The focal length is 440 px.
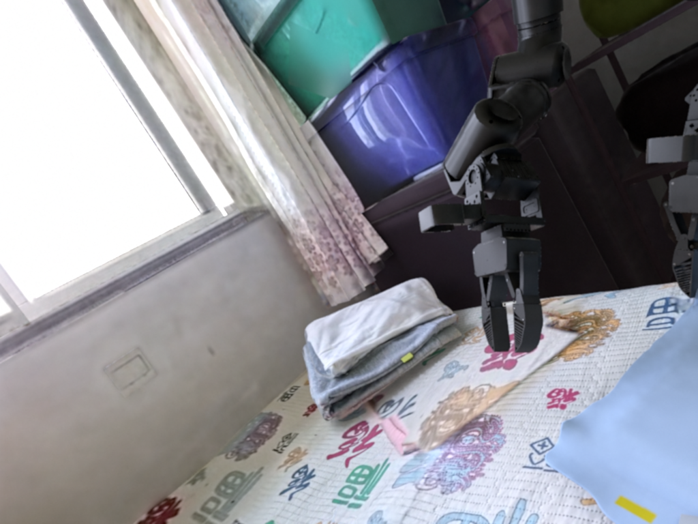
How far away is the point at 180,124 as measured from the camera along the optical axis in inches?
54.86

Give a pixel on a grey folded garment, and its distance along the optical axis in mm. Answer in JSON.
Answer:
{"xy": [354, 379], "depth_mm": 916}

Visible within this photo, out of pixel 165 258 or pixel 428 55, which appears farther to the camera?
pixel 165 258

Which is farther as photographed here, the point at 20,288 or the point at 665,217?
the point at 665,217

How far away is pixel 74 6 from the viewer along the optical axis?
1.334 m

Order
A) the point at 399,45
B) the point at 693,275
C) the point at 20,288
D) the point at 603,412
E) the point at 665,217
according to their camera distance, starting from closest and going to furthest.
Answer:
the point at 603,412 → the point at 693,275 → the point at 399,45 → the point at 20,288 → the point at 665,217

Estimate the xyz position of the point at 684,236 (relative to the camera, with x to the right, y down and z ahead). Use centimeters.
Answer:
(43.3, -3.3, 56.2)

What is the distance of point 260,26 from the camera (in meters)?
1.230

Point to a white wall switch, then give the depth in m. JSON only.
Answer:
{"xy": [131, 376], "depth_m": 1.040}

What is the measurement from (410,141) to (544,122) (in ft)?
1.416

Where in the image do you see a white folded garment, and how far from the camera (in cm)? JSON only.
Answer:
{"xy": [346, 346], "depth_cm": 99.0}

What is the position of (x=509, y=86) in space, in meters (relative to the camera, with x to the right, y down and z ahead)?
(0.291, -0.317, 0.791)

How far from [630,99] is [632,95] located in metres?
0.010

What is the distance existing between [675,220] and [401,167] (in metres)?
0.669

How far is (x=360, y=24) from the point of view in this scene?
1.018 meters

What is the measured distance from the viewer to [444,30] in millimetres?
1115

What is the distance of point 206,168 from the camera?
141.0 centimetres

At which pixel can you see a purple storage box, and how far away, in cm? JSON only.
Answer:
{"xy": [417, 112], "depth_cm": 105.9}

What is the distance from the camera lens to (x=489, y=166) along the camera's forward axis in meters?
0.599

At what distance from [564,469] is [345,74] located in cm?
98.6

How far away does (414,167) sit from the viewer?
112.4cm
